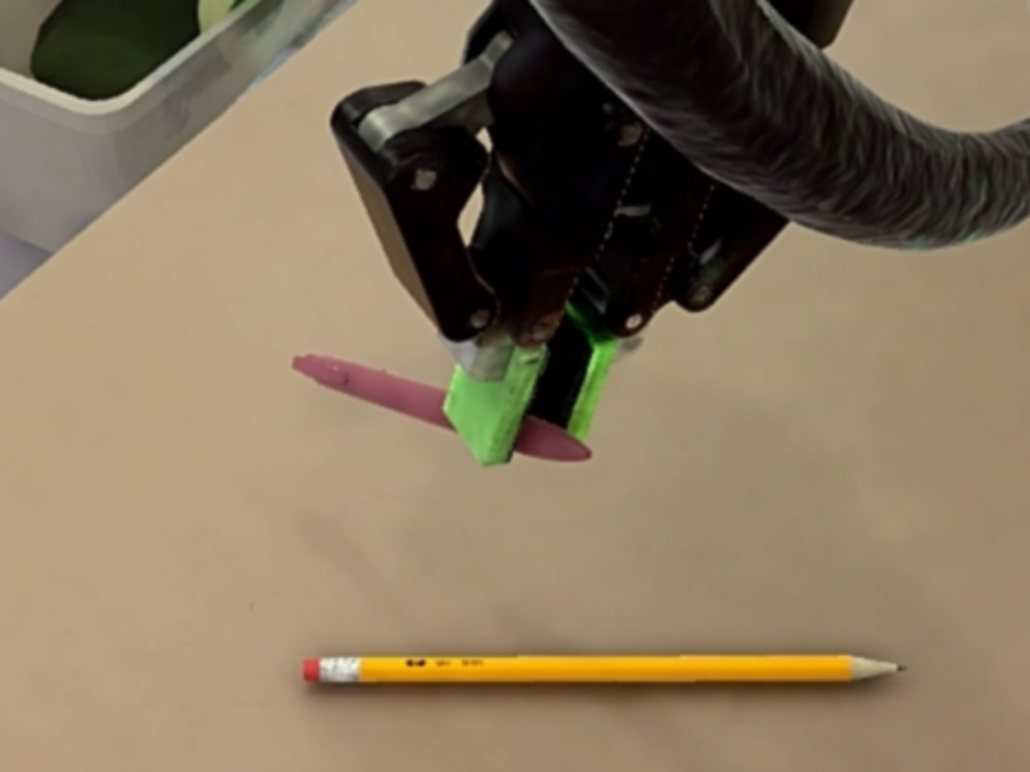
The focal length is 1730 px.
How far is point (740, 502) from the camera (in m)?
0.581
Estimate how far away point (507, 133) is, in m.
0.359
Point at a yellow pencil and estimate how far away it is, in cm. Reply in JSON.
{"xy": [320, 669], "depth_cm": 52.5}
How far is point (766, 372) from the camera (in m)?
0.626
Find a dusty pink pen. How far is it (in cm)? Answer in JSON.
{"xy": [346, 377], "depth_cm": 49.2}
